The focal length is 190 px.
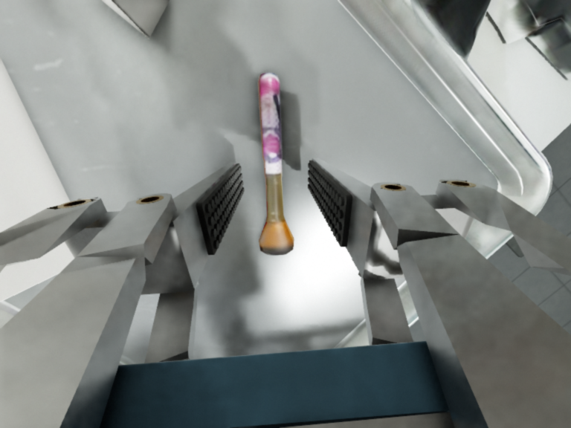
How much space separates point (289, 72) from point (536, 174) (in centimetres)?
20.9

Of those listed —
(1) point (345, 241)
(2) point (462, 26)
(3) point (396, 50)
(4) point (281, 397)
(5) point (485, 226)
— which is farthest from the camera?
(5) point (485, 226)

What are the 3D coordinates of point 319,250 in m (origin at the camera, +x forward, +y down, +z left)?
(0.179, 0.034, -0.032)

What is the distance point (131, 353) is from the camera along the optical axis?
20.1 cm

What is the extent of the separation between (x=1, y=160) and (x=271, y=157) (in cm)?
17.7

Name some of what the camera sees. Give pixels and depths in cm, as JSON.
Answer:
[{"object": "brush", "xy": [277, 226], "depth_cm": 16.5}]

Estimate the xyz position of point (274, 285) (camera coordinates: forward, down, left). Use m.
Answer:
(0.186, 0.070, 0.011)

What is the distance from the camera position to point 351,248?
0.214 feet

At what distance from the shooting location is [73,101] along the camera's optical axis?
143 mm

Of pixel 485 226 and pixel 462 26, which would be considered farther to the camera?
pixel 485 226

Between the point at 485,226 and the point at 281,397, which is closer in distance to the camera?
the point at 281,397

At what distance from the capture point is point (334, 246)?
0.585ft

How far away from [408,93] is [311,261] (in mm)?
159

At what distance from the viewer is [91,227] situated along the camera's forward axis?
0.045 metres

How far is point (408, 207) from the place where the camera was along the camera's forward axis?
0.124ft

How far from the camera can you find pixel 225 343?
0.661 ft

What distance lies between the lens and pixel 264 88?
137 millimetres

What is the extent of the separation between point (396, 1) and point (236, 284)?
24.3 centimetres
